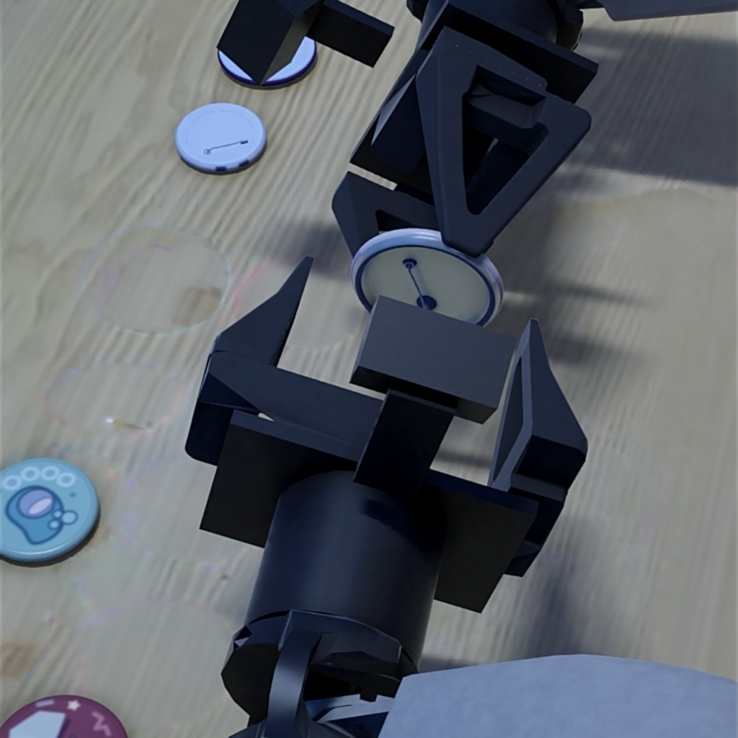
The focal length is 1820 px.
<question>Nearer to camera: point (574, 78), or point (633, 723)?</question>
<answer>Point (633, 723) is nearer.</answer>
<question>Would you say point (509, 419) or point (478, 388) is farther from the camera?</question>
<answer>Point (509, 419) is the more distant one.</answer>
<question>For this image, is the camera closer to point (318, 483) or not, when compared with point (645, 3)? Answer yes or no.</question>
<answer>Yes</answer>
